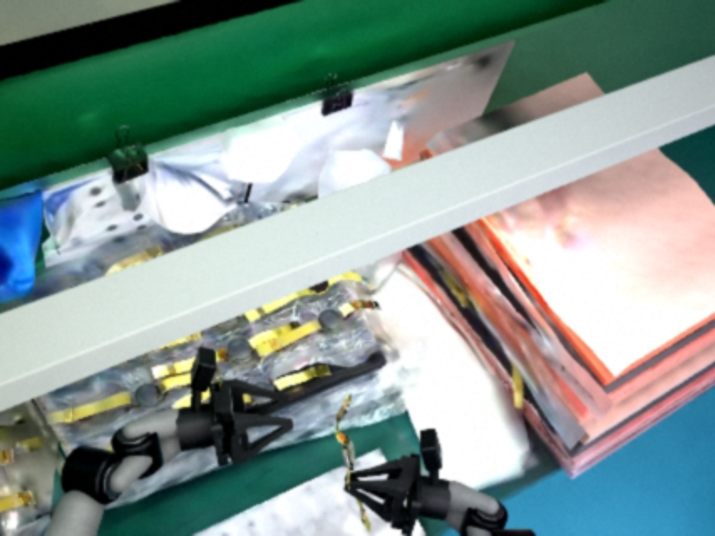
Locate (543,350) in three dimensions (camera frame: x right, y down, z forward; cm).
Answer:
(28.3, 12.6, 139.0)

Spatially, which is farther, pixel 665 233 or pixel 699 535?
pixel 699 535

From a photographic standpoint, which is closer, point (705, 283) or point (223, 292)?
point (223, 292)

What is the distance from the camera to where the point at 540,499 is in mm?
2305

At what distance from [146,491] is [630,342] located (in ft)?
2.45

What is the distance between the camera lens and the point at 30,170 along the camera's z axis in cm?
143.4

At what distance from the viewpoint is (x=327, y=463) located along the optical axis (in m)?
1.51

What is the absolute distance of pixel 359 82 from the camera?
5.080 feet

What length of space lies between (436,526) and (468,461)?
0.415ft

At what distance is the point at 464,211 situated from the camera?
2.767 ft

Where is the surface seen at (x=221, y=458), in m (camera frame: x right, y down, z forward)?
(-0.173, 0.242, 1.171)

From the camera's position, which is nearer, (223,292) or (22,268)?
(223,292)

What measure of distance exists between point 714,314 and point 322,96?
716mm

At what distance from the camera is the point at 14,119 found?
4.387ft

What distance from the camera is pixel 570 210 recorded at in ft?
4.80

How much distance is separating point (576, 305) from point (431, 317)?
360 mm

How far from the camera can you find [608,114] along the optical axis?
91.7 cm
